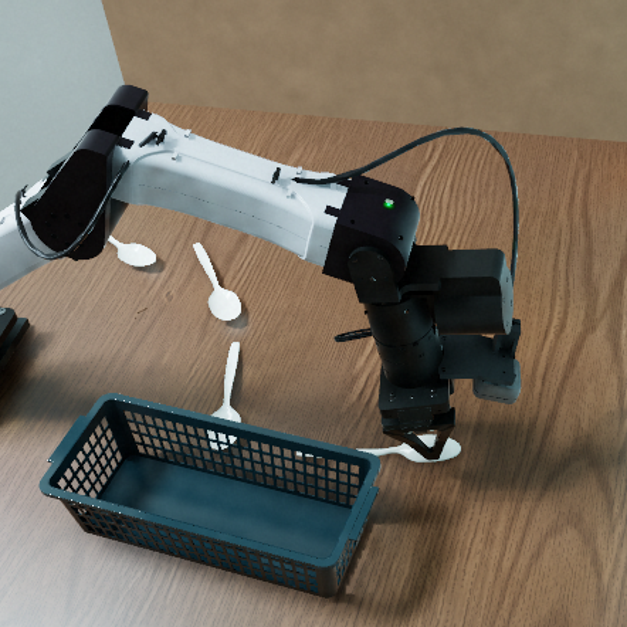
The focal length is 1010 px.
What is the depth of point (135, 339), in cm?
116.3
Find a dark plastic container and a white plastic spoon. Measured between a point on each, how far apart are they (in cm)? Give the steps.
Dark plastic container: pixel (261, 517), depth ≈ 98.6 cm
White plastic spoon: pixel (229, 307), depth ≈ 119.0 cm
Gap across the image ≈ 23.5 cm
Depth gap = 119.0 − 98.6 = 20.4 cm
Distance = √(gap across the image² + depth gap²) = √(23.5² + 20.4²) = 31.1 cm
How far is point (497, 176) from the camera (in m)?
1.344
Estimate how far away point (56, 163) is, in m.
0.873
